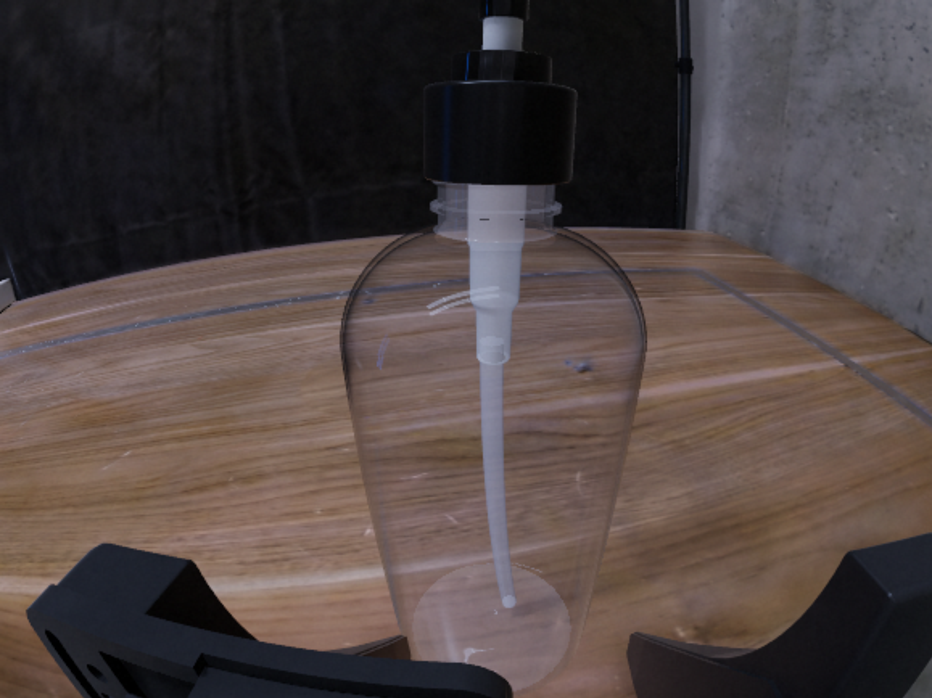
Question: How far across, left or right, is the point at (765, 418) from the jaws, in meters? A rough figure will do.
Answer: Right by 0.17 m

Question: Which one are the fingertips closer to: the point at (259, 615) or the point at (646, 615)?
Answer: The point at (646, 615)

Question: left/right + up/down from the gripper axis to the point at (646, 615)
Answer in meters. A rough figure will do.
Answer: Right by 0.05 m; down by 0.02 m

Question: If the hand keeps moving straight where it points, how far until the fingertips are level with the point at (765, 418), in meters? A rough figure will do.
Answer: ~0.17 m

